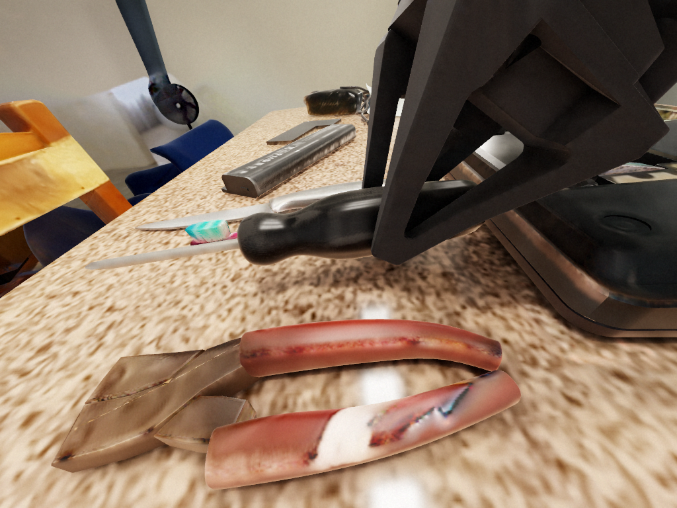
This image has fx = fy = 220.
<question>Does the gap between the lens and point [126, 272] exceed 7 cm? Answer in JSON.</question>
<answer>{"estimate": true}</answer>
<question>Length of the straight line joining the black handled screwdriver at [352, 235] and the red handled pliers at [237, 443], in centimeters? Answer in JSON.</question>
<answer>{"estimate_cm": 7.4}</answer>
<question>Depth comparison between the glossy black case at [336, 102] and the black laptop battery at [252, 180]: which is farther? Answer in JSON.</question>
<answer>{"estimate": "glossy black case"}</answer>
